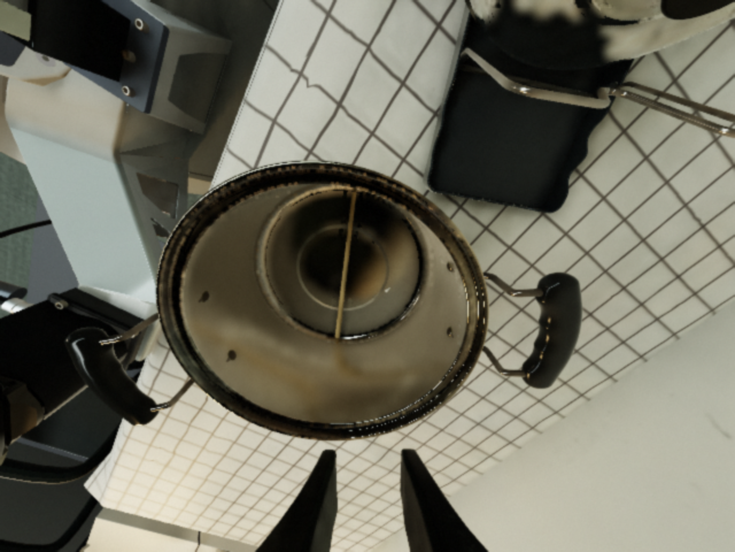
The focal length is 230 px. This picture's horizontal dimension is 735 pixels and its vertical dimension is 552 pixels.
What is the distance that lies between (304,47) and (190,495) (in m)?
0.769

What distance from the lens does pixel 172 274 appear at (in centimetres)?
15.2

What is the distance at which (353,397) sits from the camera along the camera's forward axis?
23.7 cm

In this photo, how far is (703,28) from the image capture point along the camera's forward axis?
142mm

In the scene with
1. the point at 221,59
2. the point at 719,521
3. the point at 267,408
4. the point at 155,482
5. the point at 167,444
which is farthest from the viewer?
the point at 155,482

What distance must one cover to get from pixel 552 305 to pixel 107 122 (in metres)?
0.453

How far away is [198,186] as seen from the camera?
52.6 centimetres

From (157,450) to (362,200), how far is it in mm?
570

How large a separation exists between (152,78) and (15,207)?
1.516 meters

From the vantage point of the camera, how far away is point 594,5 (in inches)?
5.01

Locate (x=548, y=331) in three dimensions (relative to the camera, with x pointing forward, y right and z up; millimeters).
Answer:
(135, 105, -32)

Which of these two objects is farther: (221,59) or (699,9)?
(221,59)

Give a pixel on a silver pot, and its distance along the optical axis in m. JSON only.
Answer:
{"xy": [389, 360], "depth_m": 0.264}

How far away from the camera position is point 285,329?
29.1cm

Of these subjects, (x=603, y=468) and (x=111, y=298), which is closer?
(x=111, y=298)

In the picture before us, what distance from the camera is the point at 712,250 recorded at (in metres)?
0.272

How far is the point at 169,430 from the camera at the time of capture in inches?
15.76

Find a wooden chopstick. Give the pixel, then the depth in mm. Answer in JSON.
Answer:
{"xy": [339, 324], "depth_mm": 301}

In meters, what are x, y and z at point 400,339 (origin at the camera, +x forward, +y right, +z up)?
(0.279, 0.039, -0.076)

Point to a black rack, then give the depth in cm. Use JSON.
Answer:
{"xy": [520, 137], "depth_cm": 22.4}
